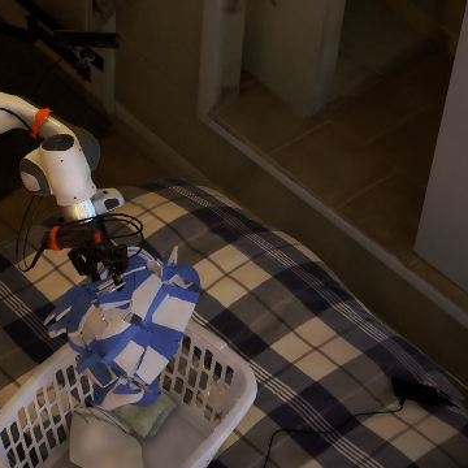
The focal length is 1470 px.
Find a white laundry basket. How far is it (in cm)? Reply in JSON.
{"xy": [191, 436], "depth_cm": 350.5}
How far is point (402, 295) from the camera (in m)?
4.372
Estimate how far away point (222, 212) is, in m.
3.983
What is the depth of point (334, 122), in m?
4.722
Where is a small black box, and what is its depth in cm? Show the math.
Location: (406, 390)
Edges: (392, 391), (437, 392)
Size in pixels = sqrt((437 - 392)^2 + (392 - 391)^2) = 45 px
Physical size ≈ 11.1 cm
Depth = focal length * physical size / size in pixels = 1470 * 11.1 / 45 = 362.6 cm
